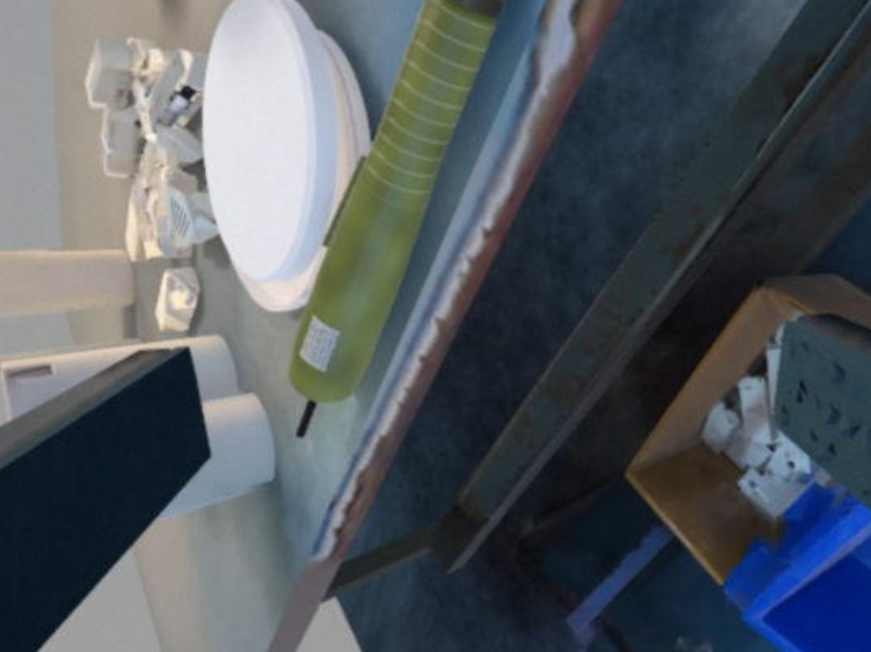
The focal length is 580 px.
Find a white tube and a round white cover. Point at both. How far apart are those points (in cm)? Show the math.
White tube: at (93, 268), depth ≈ 81.5 cm
Round white cover: at (276, 119), depth ≈ 31.4 cm
Offset in the image plane ≈ 42.0 cm
Depth offset = 81.5 - 31.4 = 50.1 cm
Straight-line distance = √(offset in the image plane² + depth offset²) = √(42.0² + 50.1²) = 65.4 cm
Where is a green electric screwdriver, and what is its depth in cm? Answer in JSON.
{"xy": [356, 315], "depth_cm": 29.7}
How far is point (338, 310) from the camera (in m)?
0.295
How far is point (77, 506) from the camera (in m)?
0.067
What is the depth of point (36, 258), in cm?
78.3
